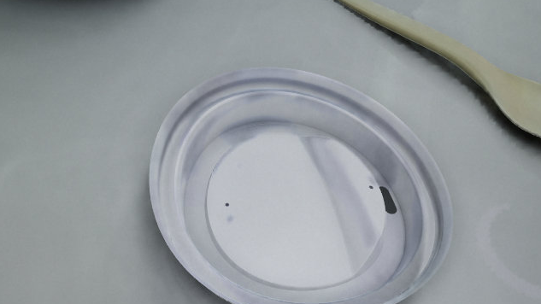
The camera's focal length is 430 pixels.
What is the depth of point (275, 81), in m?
0.165
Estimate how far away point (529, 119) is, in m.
0.189
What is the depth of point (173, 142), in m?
0.145
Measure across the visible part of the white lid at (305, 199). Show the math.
True size ≈ 9.7 cm
Endpoints: (153, 149), (448, 247)
Size in the image = sqrt((448 - 153)^2 + (247 - 149)^2) = 311 px
